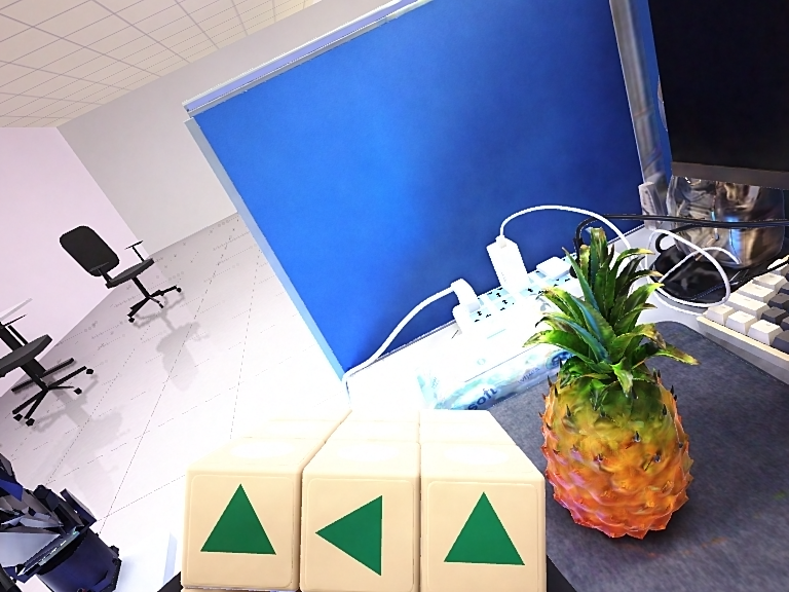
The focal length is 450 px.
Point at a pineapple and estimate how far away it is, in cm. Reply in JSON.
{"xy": [622, 470], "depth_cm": 29.4}
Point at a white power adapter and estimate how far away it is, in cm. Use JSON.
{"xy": [502, 249], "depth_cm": 64.9}
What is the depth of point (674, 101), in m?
0.431
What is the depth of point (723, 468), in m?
0.346
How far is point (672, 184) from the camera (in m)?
0.550
